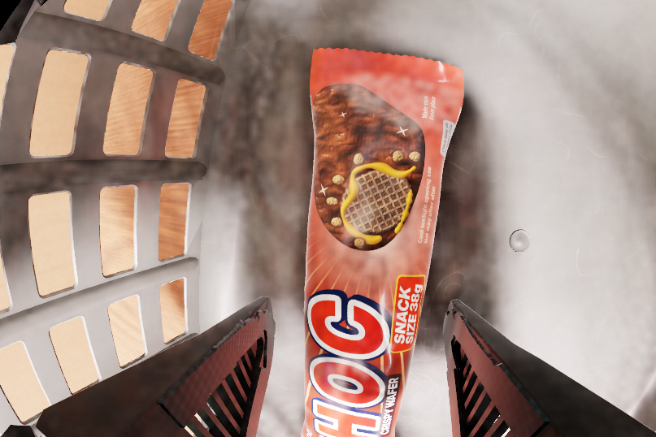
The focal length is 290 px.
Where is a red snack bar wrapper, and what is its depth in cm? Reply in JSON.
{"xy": [369, 94], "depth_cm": 7.8}
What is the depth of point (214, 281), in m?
0.113
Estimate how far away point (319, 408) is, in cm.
9.9
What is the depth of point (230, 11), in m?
0.072
